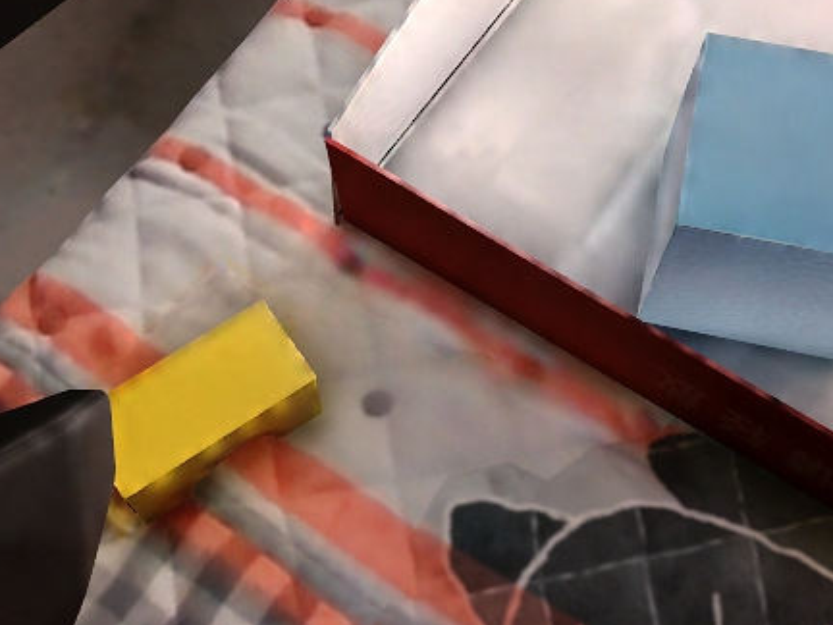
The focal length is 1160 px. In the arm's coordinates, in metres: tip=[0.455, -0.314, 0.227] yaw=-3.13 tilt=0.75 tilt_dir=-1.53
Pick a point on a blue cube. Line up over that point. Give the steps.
Blue cube: pixel (783, 201)
Spot straight below the gripper: below the image
Error right in the image ≈ 0.081 m
Error up in the image ≈ 0.108 m
Image right, in the arm's axes = (cos(yaw), sin(yaw)) = (cos(-3.13), sin(-3.13)) = (-1.000, -0.012)
Image up, in the arm's axes = (-sin(yaw), cos(yaw)) = (0.012, -1.000)
Move = error right × image right + error up × image up = 0.081 × (-1.000, -0.012) + 0.108 × (0.012, -1.000) = (-0.080, -0.109) m
Target = tip + move = (0.455, -0.314) + (-0.080, -0.109) = (0.375, -0.423) m
Distance to move = √((-0.080)² + (-0.109)²) = 0.135 m
Lined up before the move (within 0.02 m)? 0.135 ≥ 0.02, so no
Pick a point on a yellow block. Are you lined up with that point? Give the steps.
Yellow block: pixel (168, 434)
Spot straight below the gripper: below the image
Error right in the image ≈ -0.076 m
Error up in the image ≈ 0.060 m
Image right, in the arm's axes = (cos(yaw), sin(yaw)) = (cos(-3.13), sin(-3.13)) = (-1.000, -0.012)
Image up, in the arm's axes = (-sin(yaw), cos(yaw)) = (0.012, -1.000)
Move = error right × image right + error up × image up = -0.076 × (-1.000, -0.012) + 0.060 × (0.012, -1.000) = (0.077, -0.059) m
Target = tip + move = (0.455, -0.314) + (0.077, -0.059) = (0.532, -0.373) m
Distance to move = √(0.077² + (-0.059)²) = 0.097 m
Lined up (within 0.02 m)? 0.097 ≥ 0.02, so no
